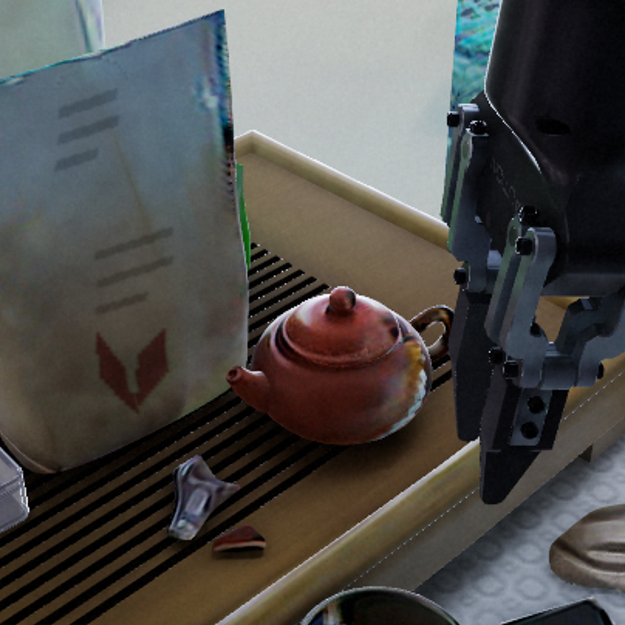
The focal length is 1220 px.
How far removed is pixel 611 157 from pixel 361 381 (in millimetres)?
251

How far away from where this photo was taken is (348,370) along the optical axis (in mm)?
569

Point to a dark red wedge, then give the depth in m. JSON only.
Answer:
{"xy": [234, 540], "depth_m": 0.538}

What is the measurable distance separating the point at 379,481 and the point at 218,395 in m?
0.099

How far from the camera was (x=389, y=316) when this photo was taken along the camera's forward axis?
591 mm

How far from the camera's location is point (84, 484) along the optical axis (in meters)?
0.571

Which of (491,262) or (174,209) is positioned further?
(174,209)

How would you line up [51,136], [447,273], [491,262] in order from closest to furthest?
[491,262] < [51,136] < [447,273]

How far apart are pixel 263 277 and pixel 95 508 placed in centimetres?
19.9

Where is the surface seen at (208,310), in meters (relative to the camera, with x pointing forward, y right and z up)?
(0.581, -0.050, 0.001)

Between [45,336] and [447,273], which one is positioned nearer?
[45,336]

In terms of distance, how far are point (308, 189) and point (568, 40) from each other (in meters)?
0.481

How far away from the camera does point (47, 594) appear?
0.519m

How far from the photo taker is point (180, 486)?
0.561m

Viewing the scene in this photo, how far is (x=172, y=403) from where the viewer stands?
1.947 ft

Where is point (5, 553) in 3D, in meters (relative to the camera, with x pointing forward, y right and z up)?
(0.536, -0.135, -0.106)

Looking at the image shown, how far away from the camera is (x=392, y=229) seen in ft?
2.478

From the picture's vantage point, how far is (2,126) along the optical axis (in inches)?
19.35

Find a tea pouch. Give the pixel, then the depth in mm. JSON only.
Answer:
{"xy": [150, 330], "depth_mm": 561}
